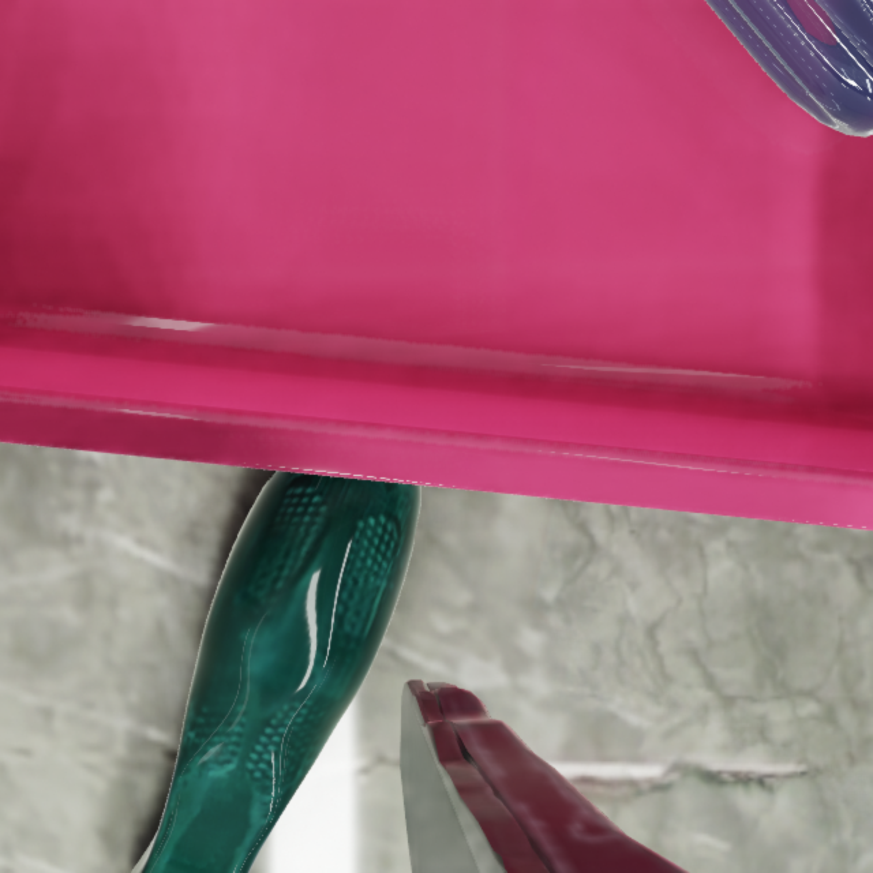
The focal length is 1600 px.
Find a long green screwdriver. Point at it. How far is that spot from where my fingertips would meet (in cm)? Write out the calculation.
Where the fingertips would meet: at (104, 661), depth ≈ 13.8 cm
Long green screwdriver: at (343, 534), depth ≈ 23.7 cm
Ahead = object depth - fingertip depth = 23.7 - 13.8 = 9.9 cm
Right of the fingertips ≈ 2.9 cm
Down from the fingertips ≈ -0.5 cm
Straight-line distance = √(ahead² + right² + down²) = √(9.9² + 2.9² + (-0.5)²) = 10.3 cm
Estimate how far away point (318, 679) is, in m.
0.240
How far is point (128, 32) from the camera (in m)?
0.188
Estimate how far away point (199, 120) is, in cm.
18.9
